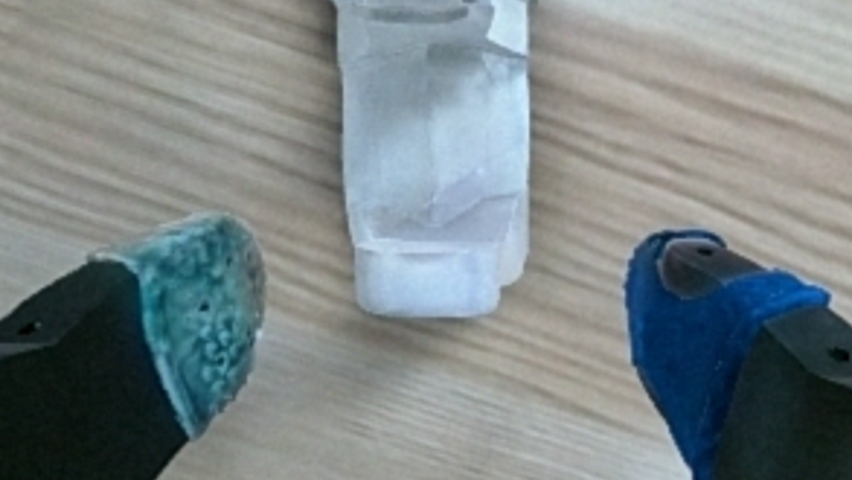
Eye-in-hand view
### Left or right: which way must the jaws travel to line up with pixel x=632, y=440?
Right

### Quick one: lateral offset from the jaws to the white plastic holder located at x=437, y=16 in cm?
0.3 centimetres left

